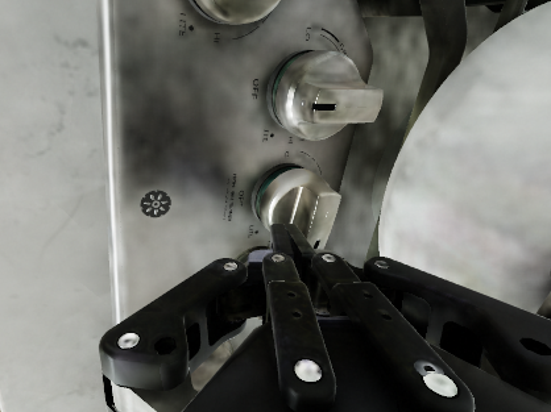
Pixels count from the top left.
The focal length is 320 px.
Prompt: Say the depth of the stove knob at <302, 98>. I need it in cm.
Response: Roughly 14.5 cm.

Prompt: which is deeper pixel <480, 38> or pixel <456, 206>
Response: Pixel <480, 38>.

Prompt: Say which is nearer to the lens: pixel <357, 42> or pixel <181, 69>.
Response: Pixel <181, 69>.

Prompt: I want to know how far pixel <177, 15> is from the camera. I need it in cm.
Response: Roughly 12.8 cm.

